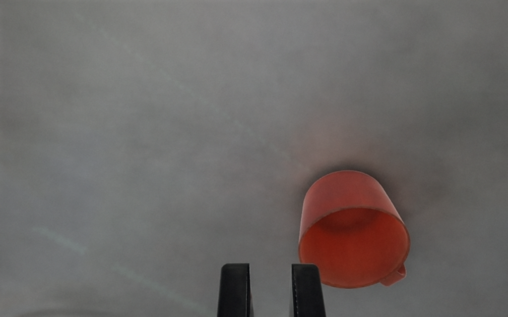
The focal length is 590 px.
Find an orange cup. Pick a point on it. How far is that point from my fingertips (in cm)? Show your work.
Where the fingertips would meet: at (266, 290), depth: about 15.2 cm
Orange cup: at (352, 206), depth: about 28.9 cm
Ahead = object depth - fingertip depth = 28.9 - 15.2 = 13.7 cm
Right of the fingertips: about 4.5 cm
Down from the fingertips: about -1.1 cm
Straight-line distance = sqrt(ahead^2 + right^2 + down^2) = sqrt(13.7^2 + 4.5^2 + (-1.1)^2) = 14.5 cm
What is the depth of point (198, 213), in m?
0.346
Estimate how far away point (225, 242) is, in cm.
35.9
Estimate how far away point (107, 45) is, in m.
0.286
